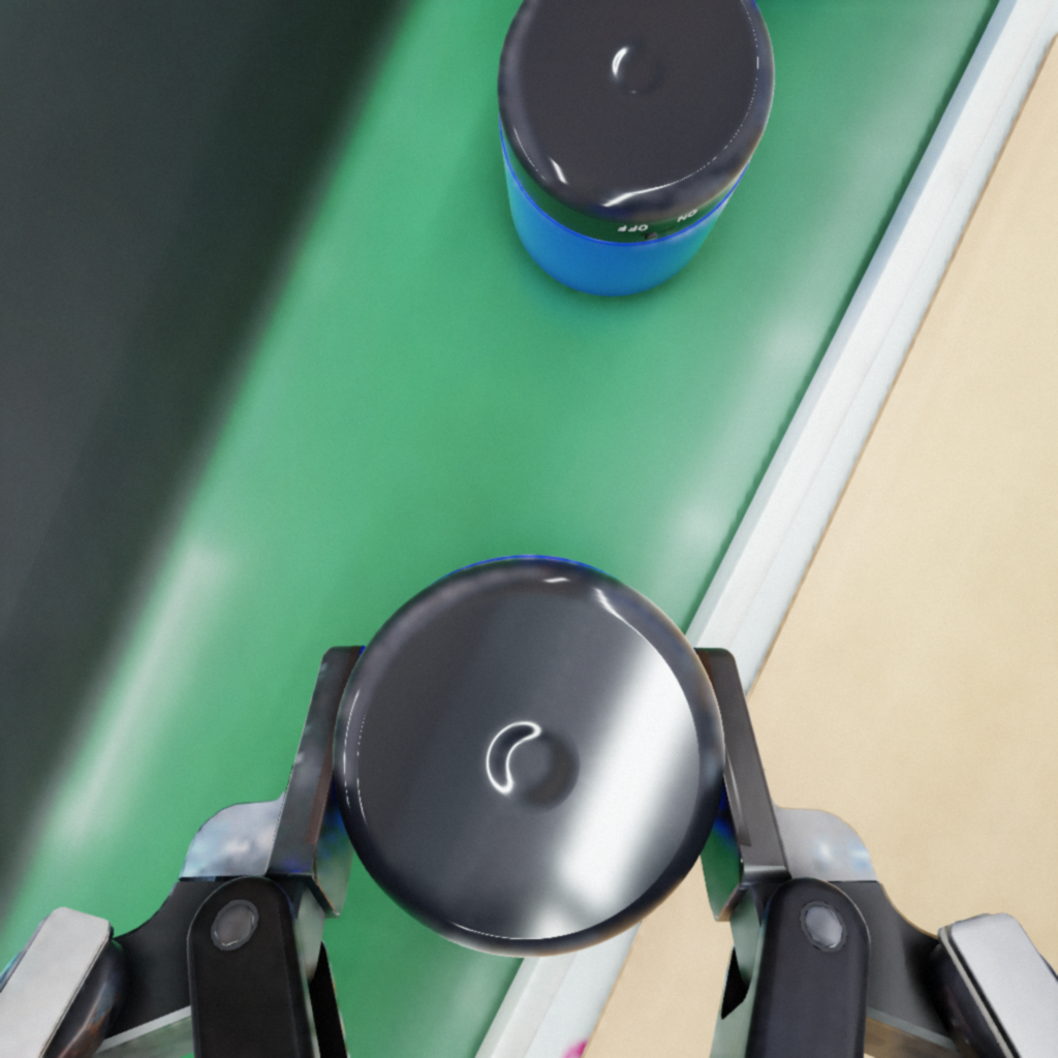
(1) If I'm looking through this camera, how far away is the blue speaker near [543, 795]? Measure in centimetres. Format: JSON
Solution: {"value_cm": 9}
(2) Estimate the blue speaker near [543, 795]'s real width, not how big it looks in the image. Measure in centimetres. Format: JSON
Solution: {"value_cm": 6}
